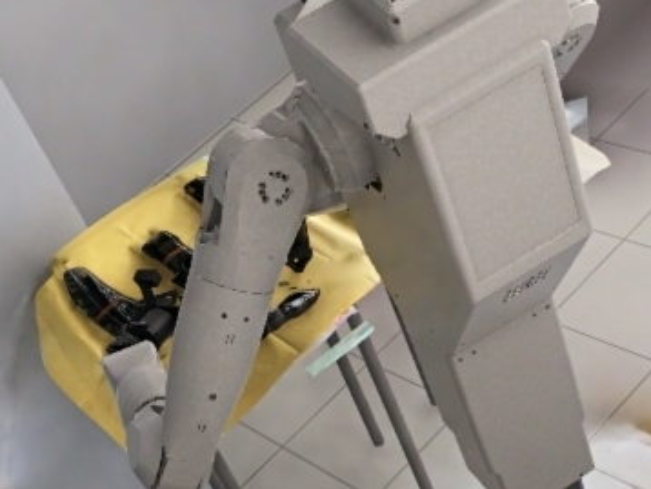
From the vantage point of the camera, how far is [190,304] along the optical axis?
1.598m

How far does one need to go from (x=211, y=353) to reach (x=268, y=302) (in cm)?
9.9

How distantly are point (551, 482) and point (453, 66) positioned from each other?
2.926 feet

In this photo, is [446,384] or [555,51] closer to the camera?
[555,51]

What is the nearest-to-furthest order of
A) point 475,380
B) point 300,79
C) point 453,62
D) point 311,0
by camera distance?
1. point 453,62
2. point 311,0
3. point 300,79
4. point 475,380

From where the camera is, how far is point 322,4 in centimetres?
144.3

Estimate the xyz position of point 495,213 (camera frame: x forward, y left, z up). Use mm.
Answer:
(1468, -198, 36)

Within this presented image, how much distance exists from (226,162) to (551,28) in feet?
1.389

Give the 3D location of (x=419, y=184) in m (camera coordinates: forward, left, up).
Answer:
(1.439, -0.107, 0.068)

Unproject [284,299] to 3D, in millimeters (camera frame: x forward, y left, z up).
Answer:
(2456, 81, -108)

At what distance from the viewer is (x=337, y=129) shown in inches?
60.56

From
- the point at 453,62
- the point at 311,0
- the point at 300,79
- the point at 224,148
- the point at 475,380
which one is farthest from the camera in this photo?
the point at 475,380

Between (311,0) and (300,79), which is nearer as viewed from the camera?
(311,0)

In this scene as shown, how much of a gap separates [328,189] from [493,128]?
27.1 cm

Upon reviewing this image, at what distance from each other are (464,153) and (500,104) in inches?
2.60

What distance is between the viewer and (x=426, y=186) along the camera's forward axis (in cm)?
141.7

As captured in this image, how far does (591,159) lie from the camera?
8.909 ft

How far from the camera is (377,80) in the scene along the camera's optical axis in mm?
1326

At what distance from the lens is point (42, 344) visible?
2.533m

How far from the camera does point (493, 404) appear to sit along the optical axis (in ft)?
6.097

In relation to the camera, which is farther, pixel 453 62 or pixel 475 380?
pixel 475 380

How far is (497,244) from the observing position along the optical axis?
4.892ft

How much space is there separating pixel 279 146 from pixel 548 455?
2.446ft
